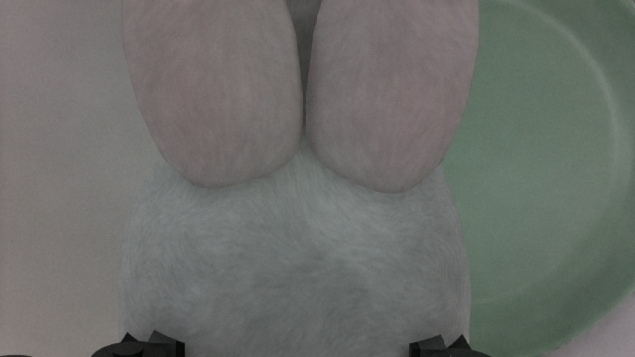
The estimated depth of the surface at (x=518, y=220) from the camera is 0.319 m.
Checking the surface at (x=546, y=181) against the surface at (x=345, y=122), the one with less depth is the surface at (x=345, y=122).
Between the surface at (x=622, y=11) and the surface at (x=247, y=299), the more distant from the lens is the surface at (x=622, y=11).
As the crow flies, the surface at (x=345, y=122) to the surface at (x=546, y=181) is 0.235 m.
Measured point to point, the surface at (x=249, y=179) and the surface at (x=247, y=299) are 0.021 m apart.
